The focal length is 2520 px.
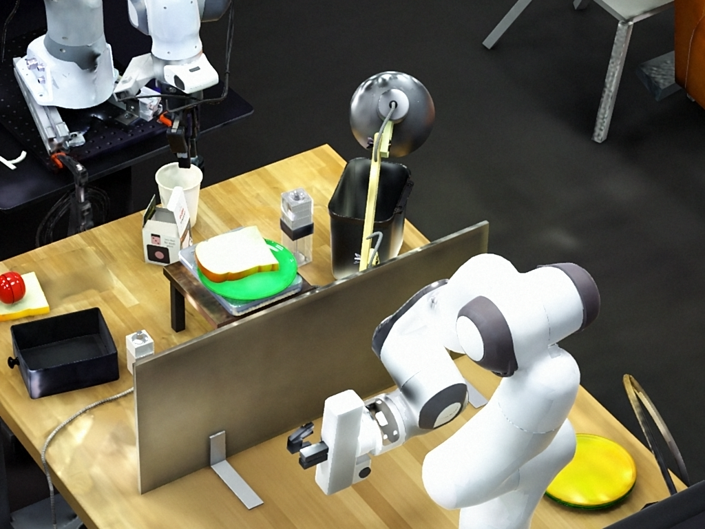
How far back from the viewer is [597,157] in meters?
6.27

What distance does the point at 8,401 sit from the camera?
14.611 ft

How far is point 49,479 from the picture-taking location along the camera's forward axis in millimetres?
4296

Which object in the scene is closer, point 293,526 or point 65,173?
point 293,526

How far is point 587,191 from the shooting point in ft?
20.20

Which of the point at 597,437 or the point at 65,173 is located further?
the point at 65,173

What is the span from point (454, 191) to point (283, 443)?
186.8cm

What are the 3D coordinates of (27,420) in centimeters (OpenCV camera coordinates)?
(-57.0, 27.4, 441.7)

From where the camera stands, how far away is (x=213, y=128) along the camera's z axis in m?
5.11

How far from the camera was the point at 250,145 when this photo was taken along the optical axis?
20.597 ft

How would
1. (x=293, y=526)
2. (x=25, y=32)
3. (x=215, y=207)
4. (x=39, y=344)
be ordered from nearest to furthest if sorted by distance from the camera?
1. (x=293, y=526)
2. (x=39, y=344)
3. (x=215, y=207)
4. (x=25, y=32)

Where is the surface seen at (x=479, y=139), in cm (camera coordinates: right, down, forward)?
(31.9, -31.4, 631.8)

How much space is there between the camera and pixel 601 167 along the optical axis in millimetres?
6236

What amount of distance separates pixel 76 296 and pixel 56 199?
1439mm

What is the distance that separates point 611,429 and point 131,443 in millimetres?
841

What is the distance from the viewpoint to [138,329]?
461.4 centimetres

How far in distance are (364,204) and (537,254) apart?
122.2 cm
